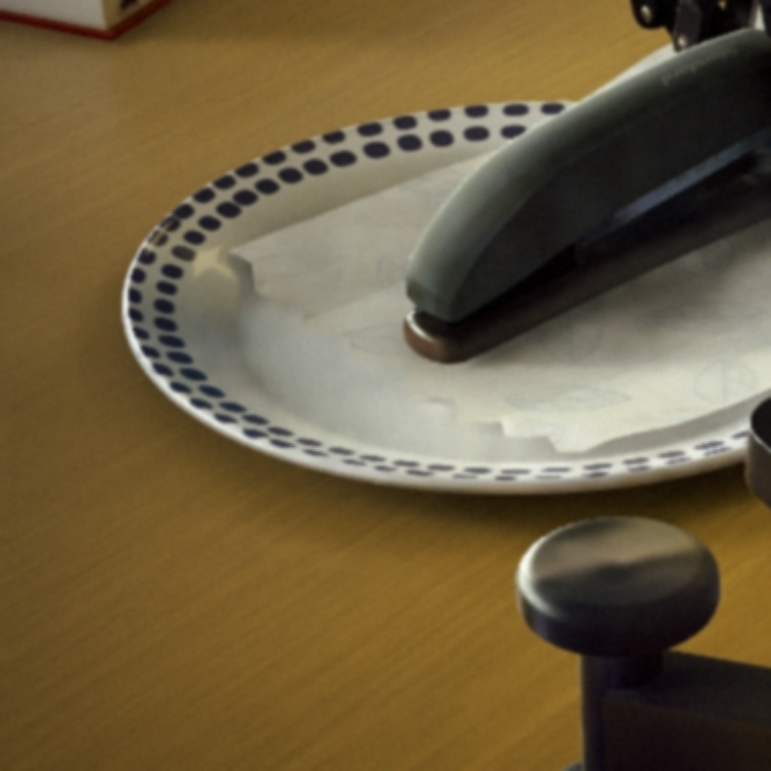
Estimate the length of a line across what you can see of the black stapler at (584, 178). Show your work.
Physical size ≈ 6.0 cm
Edges: (555, 115), (632, 280)
Size in the image = √((632 − 555)² + (280 − 115)²) = 182 px
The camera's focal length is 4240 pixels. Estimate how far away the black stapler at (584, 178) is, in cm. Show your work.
Distance from the camera = focal length × physical size / size in the image = 4240 × 6.0 / 182 = 139.8 cm
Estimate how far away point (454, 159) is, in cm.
145.5
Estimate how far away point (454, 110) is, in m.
1.470
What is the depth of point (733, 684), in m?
0.785
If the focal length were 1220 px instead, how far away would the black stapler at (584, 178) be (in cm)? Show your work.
Distance from the camera = focal length × physical size / size in the image = 1220 × 6.0 / 182 = 40.2 cm
